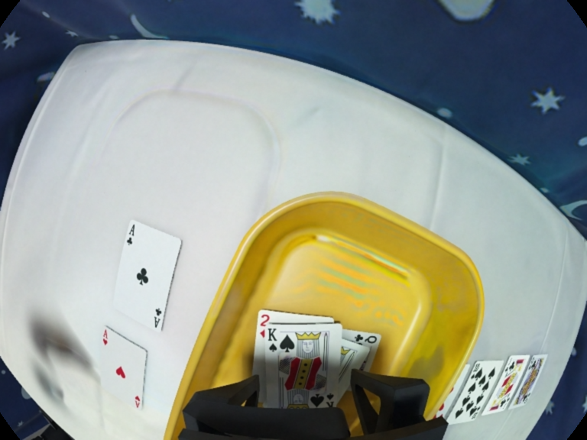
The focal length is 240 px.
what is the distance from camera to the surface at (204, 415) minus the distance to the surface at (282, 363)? Around -0.09 m, I think.
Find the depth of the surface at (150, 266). I'd estimate 0.18 m.
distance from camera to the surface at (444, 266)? Maybe 0.14 m.
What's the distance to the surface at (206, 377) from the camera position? The surface at (206, 377) sits about 0.14 m away.
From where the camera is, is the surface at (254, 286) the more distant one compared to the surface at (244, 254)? yes
